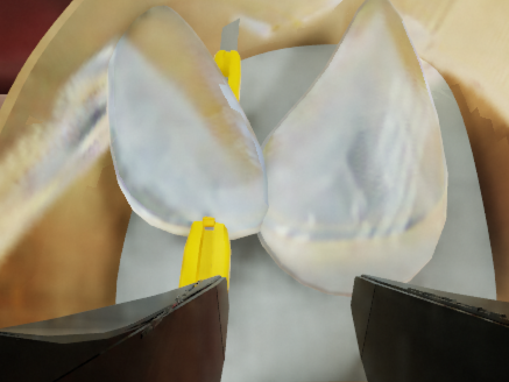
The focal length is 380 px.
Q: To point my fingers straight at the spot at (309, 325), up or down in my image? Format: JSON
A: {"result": "down"}
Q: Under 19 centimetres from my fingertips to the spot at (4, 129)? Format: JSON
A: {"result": true}
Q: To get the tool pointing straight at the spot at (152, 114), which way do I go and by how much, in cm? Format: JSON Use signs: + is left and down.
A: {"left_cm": 5.8, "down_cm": -0.7}
